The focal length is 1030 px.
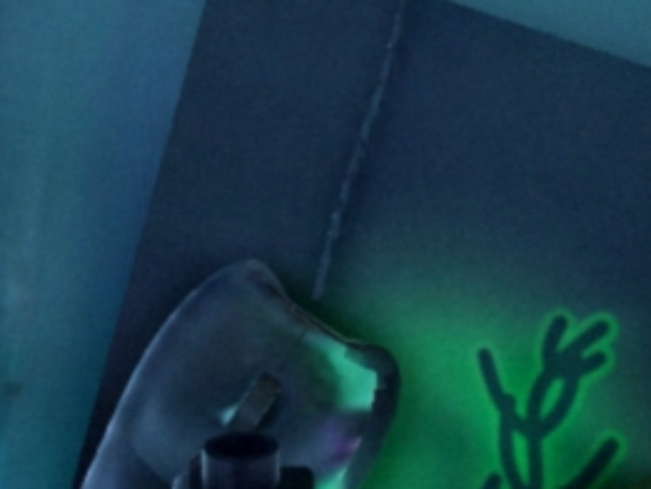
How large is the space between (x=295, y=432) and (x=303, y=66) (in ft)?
0.298

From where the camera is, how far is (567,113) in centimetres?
24.7

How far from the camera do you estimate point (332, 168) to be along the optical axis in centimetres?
26.5

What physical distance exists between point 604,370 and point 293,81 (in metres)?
0.107

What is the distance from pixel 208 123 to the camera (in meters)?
0.271

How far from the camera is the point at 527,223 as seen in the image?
256 millimetres

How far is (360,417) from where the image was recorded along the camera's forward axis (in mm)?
260

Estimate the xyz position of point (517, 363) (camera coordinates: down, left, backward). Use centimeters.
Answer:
(2.9, -4.9, -26.4)

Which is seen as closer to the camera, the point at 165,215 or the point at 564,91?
the point at 564,91

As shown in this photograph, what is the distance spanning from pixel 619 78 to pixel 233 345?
11.4cm

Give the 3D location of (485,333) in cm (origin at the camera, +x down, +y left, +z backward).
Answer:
(2.2, -4.1, -26.5)

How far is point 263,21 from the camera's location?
0.261 m

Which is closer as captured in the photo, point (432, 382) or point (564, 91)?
point (564, 91)

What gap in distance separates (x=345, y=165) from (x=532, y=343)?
6.5cm

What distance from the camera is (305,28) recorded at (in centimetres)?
25.9

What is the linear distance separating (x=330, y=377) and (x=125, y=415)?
0.053m

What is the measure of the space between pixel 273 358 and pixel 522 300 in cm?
6.4

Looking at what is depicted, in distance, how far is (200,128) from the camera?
0.272 meters

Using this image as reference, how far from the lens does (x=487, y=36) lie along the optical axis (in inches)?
9.75

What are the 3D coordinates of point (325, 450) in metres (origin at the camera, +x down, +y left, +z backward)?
(0.049, 0.000, -0.257)
